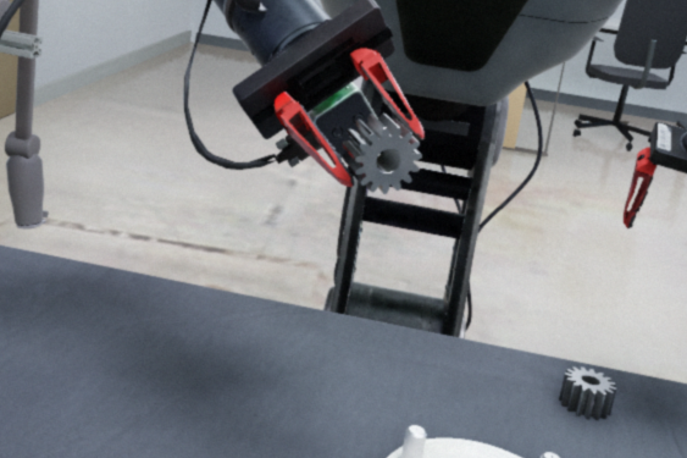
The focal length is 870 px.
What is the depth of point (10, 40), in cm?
129.4
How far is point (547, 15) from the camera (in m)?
0.866
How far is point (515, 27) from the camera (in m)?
0.889
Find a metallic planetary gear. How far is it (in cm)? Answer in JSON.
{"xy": [361, 165], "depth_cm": 50.5}
